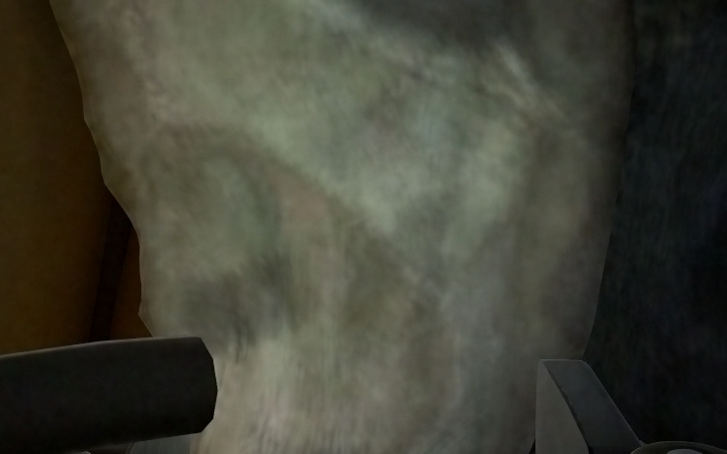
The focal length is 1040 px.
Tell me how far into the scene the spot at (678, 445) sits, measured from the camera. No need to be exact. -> 10 cm.
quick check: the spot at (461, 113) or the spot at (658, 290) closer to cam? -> The spot at (658, 290).
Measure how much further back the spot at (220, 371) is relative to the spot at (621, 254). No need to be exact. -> 5 cm.
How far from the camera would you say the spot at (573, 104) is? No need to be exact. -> 19 cm.
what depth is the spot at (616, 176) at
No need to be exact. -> 18 cm.
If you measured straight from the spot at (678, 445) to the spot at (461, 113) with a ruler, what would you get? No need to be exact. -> 10 cm.
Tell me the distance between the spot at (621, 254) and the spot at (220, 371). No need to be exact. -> 9 cm.
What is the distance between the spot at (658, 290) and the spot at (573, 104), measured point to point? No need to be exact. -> 5 cm.
